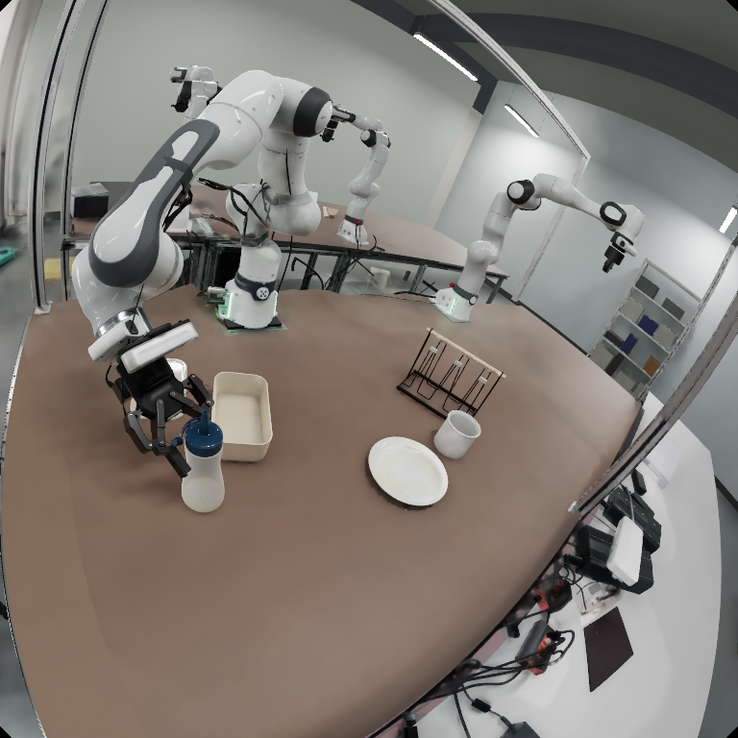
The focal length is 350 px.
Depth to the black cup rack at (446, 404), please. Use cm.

about 101.1 cm

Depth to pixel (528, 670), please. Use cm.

about 43.2 cm

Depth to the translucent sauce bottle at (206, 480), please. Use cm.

about 46.6 cm

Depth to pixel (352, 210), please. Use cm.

about 203.6 cm

